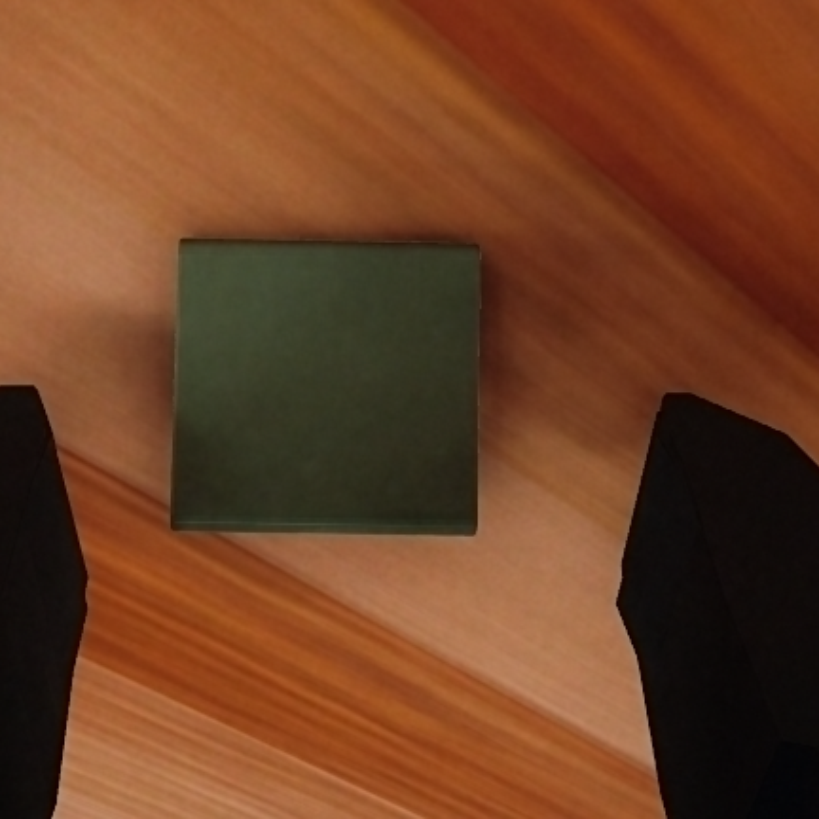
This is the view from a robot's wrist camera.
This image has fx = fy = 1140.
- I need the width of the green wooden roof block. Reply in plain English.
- Somewhere near 2.9cm.
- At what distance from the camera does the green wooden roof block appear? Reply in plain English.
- The camera is 10.8cm from the green wooden roof block.
